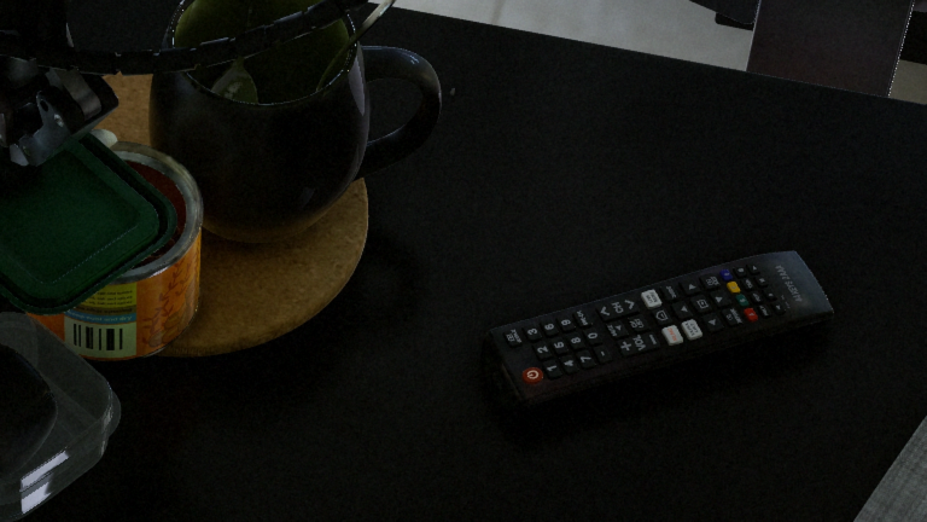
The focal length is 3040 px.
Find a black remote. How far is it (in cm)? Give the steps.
Location: (605, 355)
Edge pixels: (482, 375), (815, 278)
Span in pixels = √((815 - 482)² + (375 - 278)²) = 347 px
Real span ≈ 17.3 cm
Depth = focal length × real span / span in pixels = 3040 × 17.3 / 347 = 151.6 cm
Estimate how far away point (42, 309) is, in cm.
132.9
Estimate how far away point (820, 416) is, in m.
1.448
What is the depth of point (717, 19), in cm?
249.4
